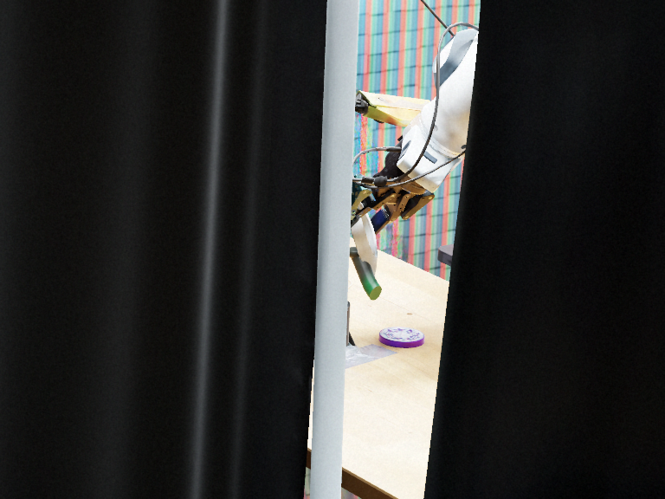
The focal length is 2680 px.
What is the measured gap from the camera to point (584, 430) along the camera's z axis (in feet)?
10.45

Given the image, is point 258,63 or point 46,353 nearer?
point 46,353

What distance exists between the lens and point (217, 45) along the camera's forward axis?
8.855ft

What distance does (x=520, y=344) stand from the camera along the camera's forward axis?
3.09m

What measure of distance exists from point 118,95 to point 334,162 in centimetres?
35.6

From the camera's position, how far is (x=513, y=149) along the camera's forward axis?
2.98 meters

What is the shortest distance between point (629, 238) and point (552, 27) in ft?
0.99

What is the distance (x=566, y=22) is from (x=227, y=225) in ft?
1.53

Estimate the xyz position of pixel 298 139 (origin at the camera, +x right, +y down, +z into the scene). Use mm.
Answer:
(-38, -121, 2949)

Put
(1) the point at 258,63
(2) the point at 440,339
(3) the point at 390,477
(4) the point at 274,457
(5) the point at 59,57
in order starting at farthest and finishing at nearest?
1. (2) the point at 440,339
2. (3) the point at 390,477
3. (4) the point at 274,457
4. (1) the point at 258,63
5. (5) the point at 59,57

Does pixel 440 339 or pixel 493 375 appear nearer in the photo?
pixel 493 375

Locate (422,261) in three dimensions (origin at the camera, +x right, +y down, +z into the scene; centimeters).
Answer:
(16.7, 2.2, 495.2)

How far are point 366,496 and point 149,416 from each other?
636 mm

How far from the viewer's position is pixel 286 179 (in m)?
2.96

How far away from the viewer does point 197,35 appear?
2.65 meters

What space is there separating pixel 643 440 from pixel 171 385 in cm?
73.0

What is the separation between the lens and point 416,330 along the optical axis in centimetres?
382.9

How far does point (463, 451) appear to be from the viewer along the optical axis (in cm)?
306.5

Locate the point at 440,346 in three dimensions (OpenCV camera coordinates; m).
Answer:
(0.153, 0.137, 3.799)

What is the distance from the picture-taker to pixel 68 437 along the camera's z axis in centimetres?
257.2

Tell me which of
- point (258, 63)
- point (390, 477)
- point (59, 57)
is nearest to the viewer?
point (59, 57)

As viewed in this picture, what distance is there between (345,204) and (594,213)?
1.277 feet

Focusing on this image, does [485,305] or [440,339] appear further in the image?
[440,339]
